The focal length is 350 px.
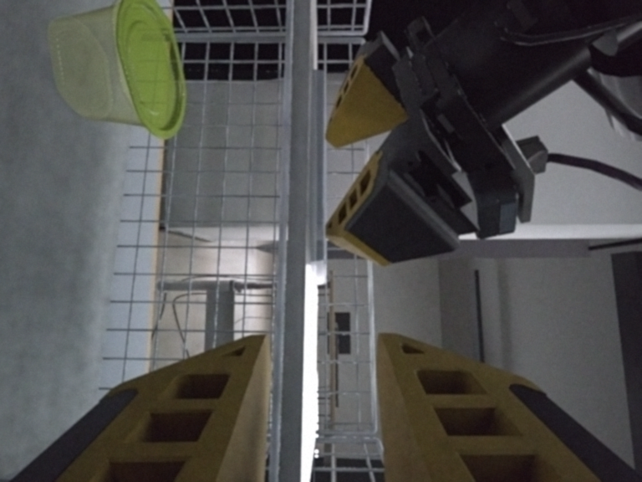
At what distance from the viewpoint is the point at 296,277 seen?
169 millimetres

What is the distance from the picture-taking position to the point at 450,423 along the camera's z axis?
6.0cm

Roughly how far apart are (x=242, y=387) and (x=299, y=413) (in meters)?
0.104

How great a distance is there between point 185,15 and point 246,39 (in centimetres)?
117.3

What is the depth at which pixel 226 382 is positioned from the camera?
0.072 meters

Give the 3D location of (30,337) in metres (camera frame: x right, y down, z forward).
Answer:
(-0.191, 0.063, 0.231)

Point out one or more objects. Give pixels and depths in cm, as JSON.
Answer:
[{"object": "translucent tub", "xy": [98, 57], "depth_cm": 24.0}]

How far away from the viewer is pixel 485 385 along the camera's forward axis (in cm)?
6.4

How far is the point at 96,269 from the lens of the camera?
29.7 centimetres

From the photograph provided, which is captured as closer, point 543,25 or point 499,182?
point 543,25

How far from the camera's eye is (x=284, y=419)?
15.6cm

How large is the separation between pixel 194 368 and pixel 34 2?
0.297 meters

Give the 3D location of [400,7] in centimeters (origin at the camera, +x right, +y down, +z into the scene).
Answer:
(28.9, -84.4, 127.3)

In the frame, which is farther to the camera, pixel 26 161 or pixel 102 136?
pixel 102 136

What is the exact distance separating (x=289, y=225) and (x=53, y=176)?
7.63 inches

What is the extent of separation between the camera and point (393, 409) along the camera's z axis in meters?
0.070

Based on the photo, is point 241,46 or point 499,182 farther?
point 241,46

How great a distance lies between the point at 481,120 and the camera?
0.533ft
